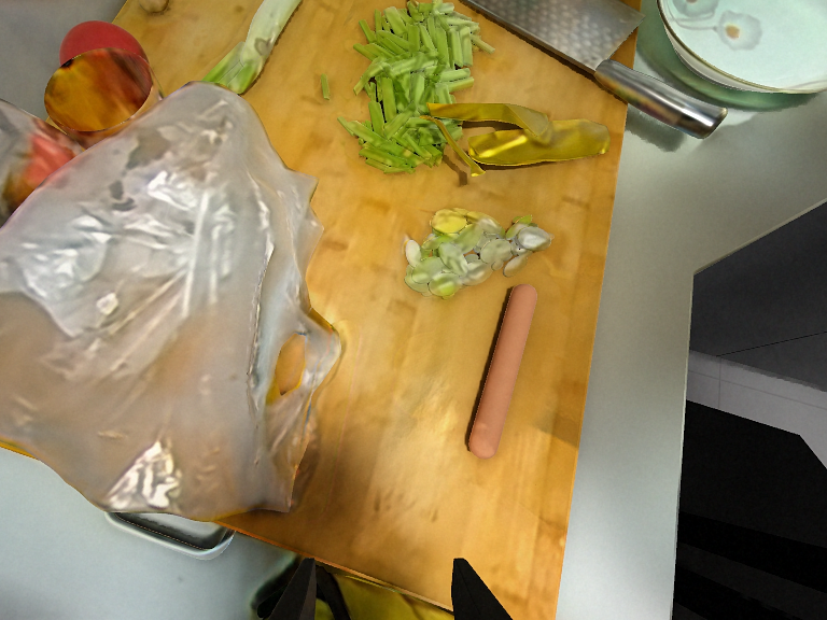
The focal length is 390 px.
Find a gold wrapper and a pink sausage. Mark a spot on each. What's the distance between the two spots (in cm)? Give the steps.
Gold wrapper: pixel (577, 132), depth ≈ 33.0 cm
Pink sausage: pixel (517, 323), depth ≈ 27.4 cm
Gap in the image plane ≈ 17.5 cm
Depth gap = 33.0 − 27.4 = 5.6 cm
Straight-line distance = √(gap in the image plane² + depth gap²) = √(17.5² + 5.6²) = 18.4 cm
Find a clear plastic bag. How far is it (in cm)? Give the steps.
Position in the image: (168, 352)
Edges: (42, 183), (294, 474)
Apparent size = √((294 − 42)² + (474 − 183)²) = 385 px
True size ≈ 23.2 cm
Depth = focal length × true size / apparent size = 390 × 23.2 / 385 = 23.5 cm
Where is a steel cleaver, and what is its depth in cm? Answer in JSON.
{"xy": [601, 24], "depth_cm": 37.1}
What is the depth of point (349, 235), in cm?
31.7
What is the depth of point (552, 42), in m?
0.364
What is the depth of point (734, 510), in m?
0.775
